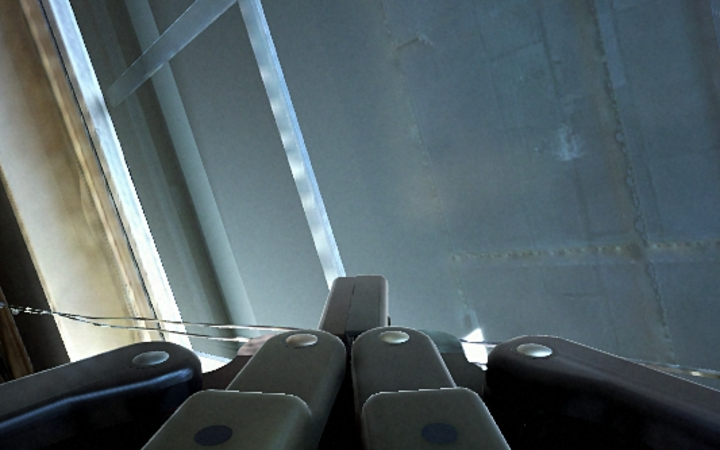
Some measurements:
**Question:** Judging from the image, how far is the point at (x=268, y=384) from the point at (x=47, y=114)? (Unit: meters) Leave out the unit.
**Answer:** 0.555

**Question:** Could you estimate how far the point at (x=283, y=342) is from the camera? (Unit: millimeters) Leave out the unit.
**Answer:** 75

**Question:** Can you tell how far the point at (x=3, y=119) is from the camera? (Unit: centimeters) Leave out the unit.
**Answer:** 50.3

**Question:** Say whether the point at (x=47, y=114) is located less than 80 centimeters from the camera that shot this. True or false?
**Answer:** True.

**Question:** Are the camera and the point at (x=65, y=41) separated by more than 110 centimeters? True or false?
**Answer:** False.

